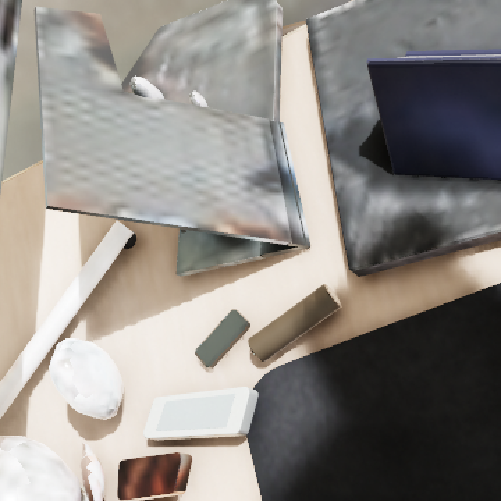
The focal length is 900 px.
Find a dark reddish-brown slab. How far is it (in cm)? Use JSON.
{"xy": [150, 479], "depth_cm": 45.2}
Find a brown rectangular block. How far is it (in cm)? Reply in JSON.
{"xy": [272, 333], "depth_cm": 43.9}
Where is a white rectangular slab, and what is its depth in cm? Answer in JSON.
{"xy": [233, 418], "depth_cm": 43.6}
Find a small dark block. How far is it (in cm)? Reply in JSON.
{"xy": [219, 341], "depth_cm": 46.0}
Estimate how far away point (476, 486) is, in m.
0.385
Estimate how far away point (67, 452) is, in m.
0.494
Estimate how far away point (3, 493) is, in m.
0.430
